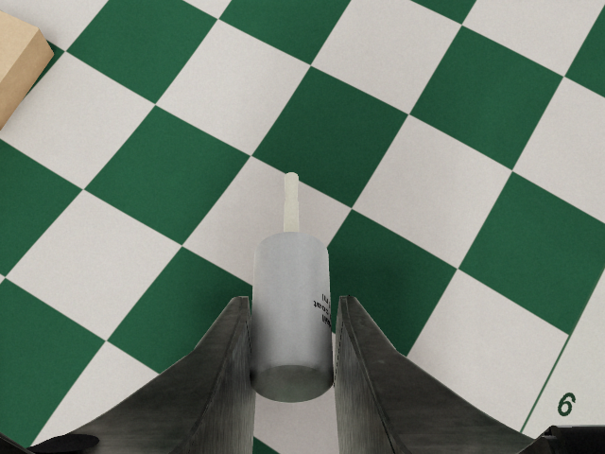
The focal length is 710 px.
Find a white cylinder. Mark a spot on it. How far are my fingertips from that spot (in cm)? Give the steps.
Where the fingertips would meet: pixel (290, 288), depth ≈ 14.1 cm
White cylinder: pixel (301, 318), depth ≈ 13.2 cm
Forward = object depth - fingertip depth = 13.2 - 14.1 = -0.9 cm
Right of the fingertips ≈ 0.2 cm
Down from the fingertips ≈ 0.5 cm
Distance = √(forward² + right² + down²) = √((-0.9)² + 0.2² + 0.5²) = 1.0 cm
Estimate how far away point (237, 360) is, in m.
0.11
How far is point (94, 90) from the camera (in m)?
0.23
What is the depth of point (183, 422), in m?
0.08
